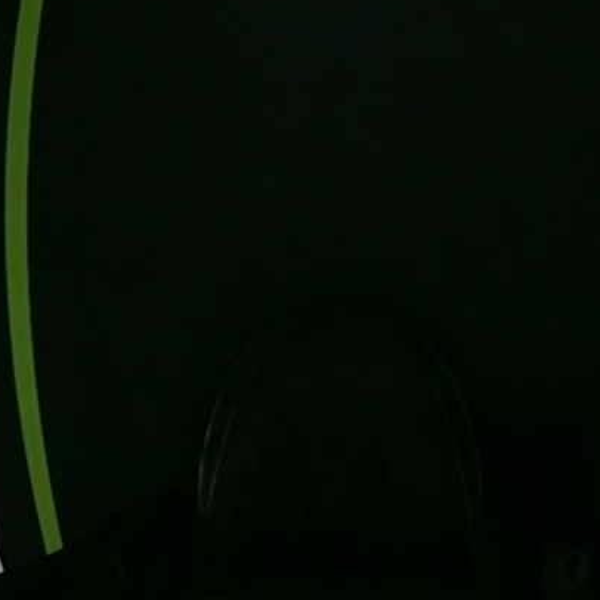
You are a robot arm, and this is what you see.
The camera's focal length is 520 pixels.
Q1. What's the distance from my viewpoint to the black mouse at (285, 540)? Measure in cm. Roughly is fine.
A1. It's roughly 7 cm from the lens.

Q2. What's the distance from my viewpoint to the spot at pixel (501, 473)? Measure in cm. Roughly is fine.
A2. It's roughly 11 cm from the lens.

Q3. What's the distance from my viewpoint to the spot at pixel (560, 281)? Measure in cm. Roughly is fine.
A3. It's roughly 10 cm from the lens.

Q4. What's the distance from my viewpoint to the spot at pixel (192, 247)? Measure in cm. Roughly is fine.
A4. It's roughly 10 cm from the lens.

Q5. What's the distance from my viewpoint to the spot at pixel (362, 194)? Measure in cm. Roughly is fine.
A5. It's roughly 10 cm from the lens.

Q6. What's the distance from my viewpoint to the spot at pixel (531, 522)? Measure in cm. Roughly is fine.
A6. It's roughly 10 cm from the lens.

